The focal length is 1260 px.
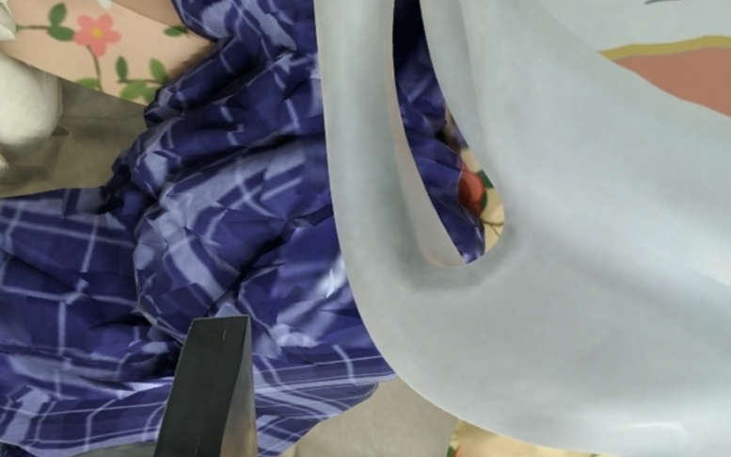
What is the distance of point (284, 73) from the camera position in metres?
0.412

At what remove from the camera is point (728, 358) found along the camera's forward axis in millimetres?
262

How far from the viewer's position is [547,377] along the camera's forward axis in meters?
0.275

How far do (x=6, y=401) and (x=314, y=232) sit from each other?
4.72 inches

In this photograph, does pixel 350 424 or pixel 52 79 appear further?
pixel 350 424

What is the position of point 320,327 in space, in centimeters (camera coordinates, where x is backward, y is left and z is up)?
(-40.5, 1.4, -3.2)

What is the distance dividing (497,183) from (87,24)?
190 millimetres

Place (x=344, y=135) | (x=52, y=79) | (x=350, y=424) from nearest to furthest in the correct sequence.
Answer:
(x=344, y=135)
(x=52, y=79)
(x=350, y=424)

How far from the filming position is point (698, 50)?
0.261m

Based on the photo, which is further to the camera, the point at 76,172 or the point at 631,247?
the point at 76,172

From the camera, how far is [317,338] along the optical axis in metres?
0.406

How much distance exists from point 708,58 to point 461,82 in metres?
0.074

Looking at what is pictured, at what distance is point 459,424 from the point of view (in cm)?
53.5

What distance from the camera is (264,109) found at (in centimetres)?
41.1

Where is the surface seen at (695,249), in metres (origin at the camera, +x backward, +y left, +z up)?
(-0.258, -0.068, -0.004)

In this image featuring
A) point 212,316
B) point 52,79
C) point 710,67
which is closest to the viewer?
point 710,67

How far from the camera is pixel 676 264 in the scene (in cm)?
26.3

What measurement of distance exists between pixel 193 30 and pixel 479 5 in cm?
17.1

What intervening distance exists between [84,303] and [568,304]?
0.654 ft

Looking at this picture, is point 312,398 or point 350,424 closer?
point 312,398

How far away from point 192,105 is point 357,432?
35.7 cm

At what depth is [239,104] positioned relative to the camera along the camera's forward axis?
1.366ft

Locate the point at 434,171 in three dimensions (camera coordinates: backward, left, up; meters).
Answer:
(-0.429, -0.023, 0.020)
